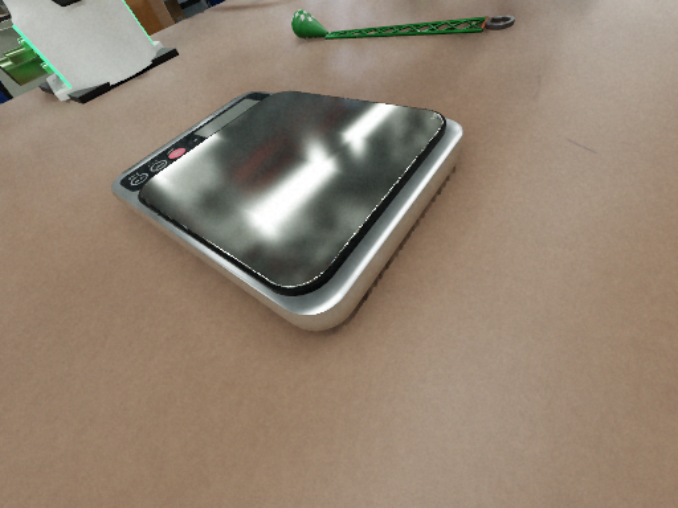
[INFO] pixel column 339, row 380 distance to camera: 103 mm
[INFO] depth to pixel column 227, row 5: 647 mm
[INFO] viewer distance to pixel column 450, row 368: 98 mm
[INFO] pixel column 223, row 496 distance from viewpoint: 88 mm
